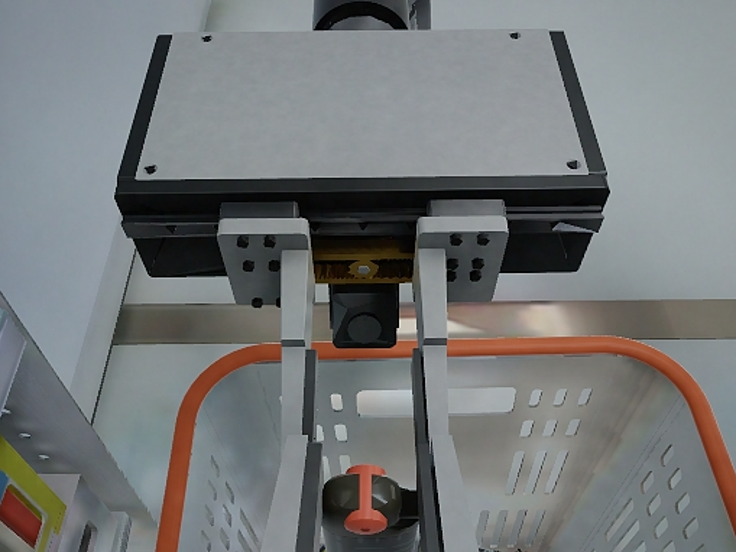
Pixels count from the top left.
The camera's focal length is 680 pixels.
more distant: pixel (307, 185) or the white basket located at (623, 419)	The white basket located at (623, 419)
more distant: pixel (560, 239) or pixel (191, 395)	Pixel (191, 395)
more distant: pixel (242, 450) or pixel (542, 54)	Pixel (242, 450)
more distant: pixel (357, 240) or pixel (431, 551)	Pixel (357, 240)
pixel (542, 54) / the white basket located at (623, 419) distance	32.6 cm
3D distance between pixel (357, 240) and pixel (307, 185)	2.7 cm
